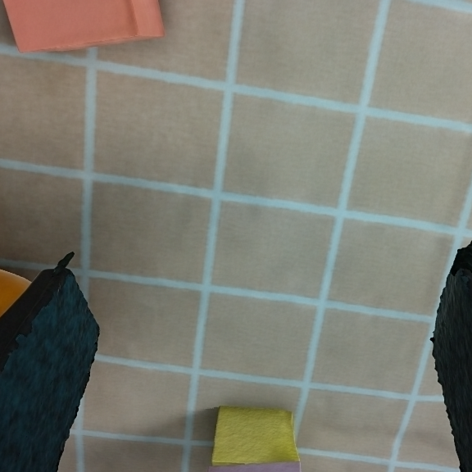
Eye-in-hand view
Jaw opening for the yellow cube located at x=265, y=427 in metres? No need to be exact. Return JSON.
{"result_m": 0.03}

